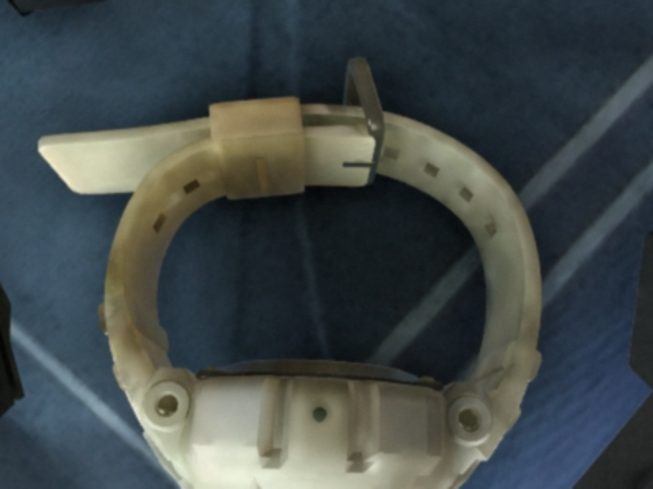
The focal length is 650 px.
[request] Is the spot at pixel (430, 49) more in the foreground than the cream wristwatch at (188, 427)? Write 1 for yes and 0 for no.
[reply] 0
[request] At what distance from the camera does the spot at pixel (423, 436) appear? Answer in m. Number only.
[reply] 0.077
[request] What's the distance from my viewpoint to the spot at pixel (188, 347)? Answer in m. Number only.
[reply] 0.116
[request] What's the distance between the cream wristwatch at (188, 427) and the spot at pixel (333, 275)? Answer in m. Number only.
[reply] 0.045
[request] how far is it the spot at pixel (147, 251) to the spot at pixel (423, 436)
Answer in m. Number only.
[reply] 0.052
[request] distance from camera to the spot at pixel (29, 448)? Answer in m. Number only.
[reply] 0.113
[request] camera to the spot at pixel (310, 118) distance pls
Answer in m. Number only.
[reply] 0.101
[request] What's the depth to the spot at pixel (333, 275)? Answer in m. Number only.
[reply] 0.118
